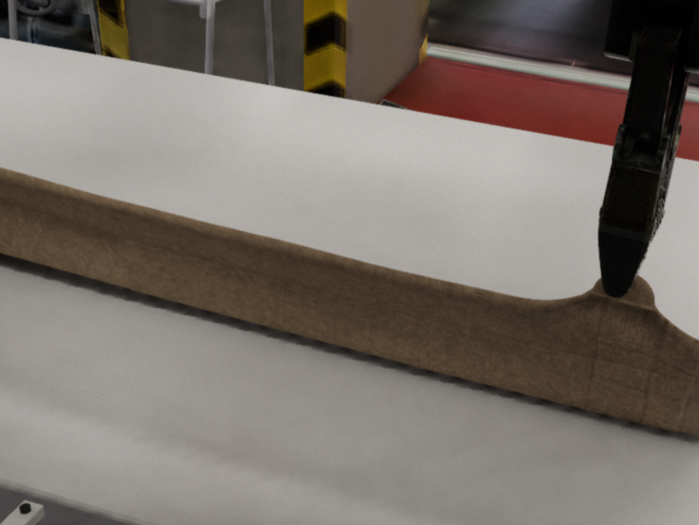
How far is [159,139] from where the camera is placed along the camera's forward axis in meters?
1.01

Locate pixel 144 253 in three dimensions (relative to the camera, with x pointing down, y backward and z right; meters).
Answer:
(-0.006, -0.723, -0.135)

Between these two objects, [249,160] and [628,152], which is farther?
[249,160]

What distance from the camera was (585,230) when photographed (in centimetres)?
87.2

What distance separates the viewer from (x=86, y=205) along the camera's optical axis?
2.304ft

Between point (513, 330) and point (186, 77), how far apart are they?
2.075ft

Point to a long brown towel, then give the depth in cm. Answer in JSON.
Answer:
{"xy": [257, 281], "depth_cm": 69.5}

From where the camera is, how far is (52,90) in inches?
43.53

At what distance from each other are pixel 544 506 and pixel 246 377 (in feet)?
0.69

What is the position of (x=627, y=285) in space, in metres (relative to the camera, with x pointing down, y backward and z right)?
(0.012, -0.568, 0.150)

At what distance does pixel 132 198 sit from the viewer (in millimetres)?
906

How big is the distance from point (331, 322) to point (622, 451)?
19.9cm

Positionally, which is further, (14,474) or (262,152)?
(262,152)

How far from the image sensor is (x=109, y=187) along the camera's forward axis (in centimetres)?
92.3

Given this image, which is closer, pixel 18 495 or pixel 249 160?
pixel 249 160

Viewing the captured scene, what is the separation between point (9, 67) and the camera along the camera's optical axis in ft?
3.79

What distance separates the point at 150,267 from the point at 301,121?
0.36m

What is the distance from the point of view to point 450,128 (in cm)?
104.8
